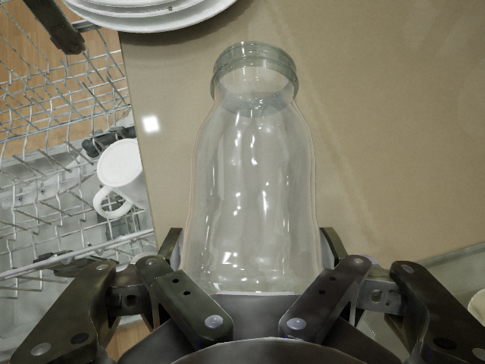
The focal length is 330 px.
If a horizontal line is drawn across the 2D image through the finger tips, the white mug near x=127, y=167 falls above it.
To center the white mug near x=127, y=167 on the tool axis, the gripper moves 6.8in left and 0.8in down.
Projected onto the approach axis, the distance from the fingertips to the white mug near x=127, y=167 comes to 11.4in.
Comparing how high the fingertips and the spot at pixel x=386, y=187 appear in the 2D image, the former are lower.
